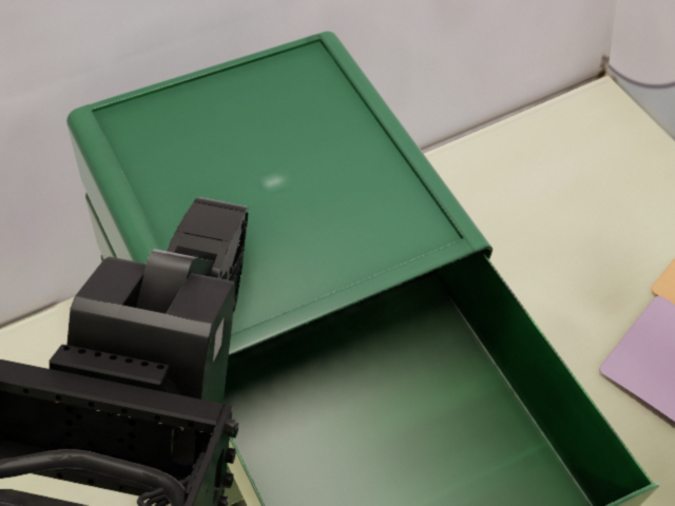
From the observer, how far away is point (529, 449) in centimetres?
52.2

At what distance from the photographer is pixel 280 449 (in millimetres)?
511

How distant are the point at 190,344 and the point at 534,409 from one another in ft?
0.864

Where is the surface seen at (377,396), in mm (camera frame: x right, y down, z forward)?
(23, 84, 534)

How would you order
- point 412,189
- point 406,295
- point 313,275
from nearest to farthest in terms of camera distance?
1. point 313,275
2. point 412,189
3. point 406,295

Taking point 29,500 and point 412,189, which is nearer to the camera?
point 29,500

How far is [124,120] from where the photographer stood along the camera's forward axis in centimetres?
55.3

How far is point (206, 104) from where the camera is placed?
565mm

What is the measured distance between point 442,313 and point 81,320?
27.9cm

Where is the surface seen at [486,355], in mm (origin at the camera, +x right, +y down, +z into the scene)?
(91, 62, 554)

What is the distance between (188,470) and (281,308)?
0.516 ft

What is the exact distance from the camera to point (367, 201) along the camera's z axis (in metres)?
0.531

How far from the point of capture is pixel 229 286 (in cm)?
36.7

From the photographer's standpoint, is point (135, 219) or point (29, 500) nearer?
point (29, 500)

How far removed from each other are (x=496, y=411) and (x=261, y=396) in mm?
138

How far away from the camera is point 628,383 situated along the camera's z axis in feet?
2.373

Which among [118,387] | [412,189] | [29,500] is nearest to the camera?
[29,500]

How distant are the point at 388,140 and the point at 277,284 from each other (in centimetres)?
12.5

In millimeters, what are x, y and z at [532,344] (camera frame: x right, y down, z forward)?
(109, 51, 510)

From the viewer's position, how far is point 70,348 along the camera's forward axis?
0.338m

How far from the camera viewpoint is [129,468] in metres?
0.316

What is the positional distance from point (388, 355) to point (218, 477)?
0.233 meters

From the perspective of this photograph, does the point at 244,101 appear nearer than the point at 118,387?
No
